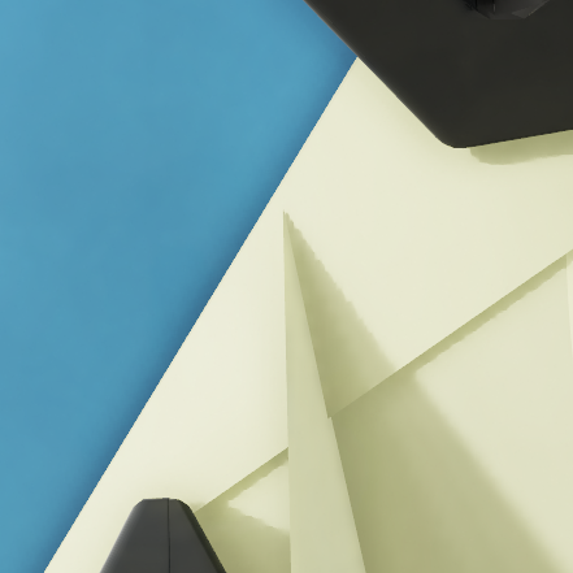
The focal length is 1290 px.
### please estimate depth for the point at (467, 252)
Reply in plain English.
Its depth is about 11.5 centimeters.

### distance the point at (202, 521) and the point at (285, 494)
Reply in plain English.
It's about 0.8 centimeters.

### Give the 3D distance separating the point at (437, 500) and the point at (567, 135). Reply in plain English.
Approximately 3.4 centimeters.

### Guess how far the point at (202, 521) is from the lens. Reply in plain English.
It's 11.8 centimeters away.

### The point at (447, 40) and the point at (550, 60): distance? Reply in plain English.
I'd say 0.8 centimeters.

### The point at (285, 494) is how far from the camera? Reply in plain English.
It's about 11.7 centimeters away.

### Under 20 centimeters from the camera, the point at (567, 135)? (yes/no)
Yes

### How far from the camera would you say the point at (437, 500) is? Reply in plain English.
Depth: 11.4 centimeters.

